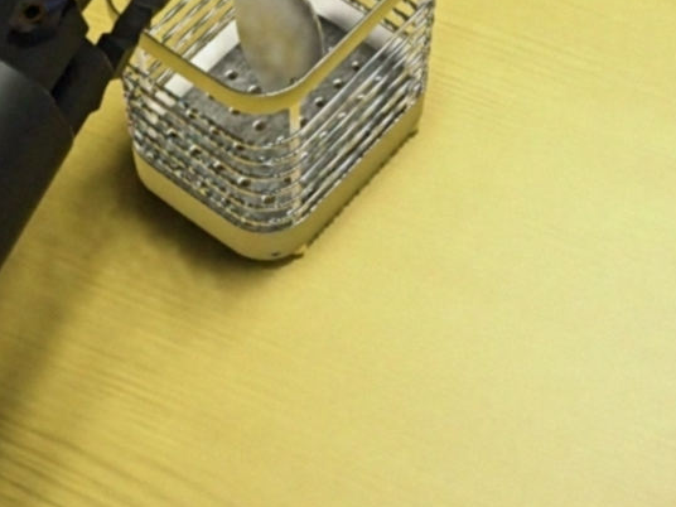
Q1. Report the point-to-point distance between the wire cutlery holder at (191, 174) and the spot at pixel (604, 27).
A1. 17.5 centimeters

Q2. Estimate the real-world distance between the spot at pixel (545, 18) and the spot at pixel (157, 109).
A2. 15.8 centimeters

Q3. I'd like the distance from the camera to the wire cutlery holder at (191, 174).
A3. 57.0 centimeters

